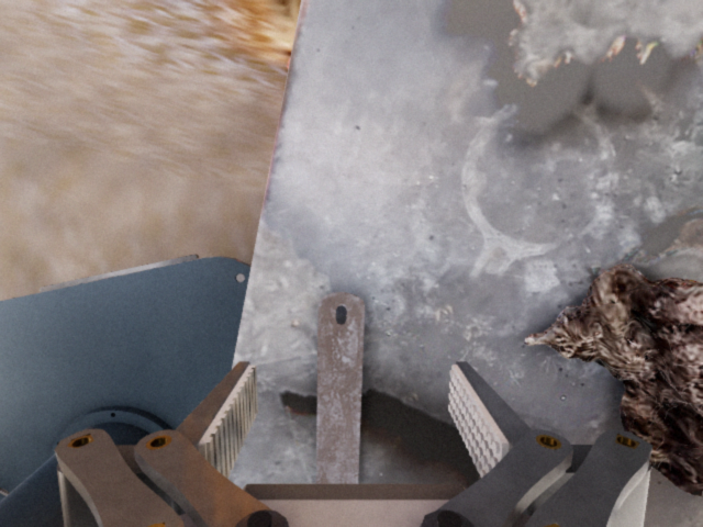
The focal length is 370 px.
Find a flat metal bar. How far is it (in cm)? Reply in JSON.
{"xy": [334, 367], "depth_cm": 20.4}
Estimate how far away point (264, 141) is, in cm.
69.7
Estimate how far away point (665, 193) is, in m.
0.196
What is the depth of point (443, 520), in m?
0.068
